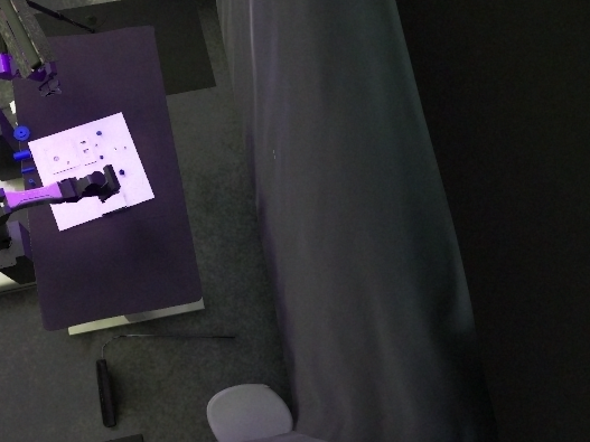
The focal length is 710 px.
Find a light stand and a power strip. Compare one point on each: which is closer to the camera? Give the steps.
Light stand: at (2, 0), depth ≈ 224.1 cm
Power strip: at (102, 379), depth ≈ 334.7 cm
Compare the depths: 224.1 < 334.7
Closer: light stand
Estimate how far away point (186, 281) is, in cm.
276.9
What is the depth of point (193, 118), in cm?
374.0
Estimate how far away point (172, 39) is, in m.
3.83
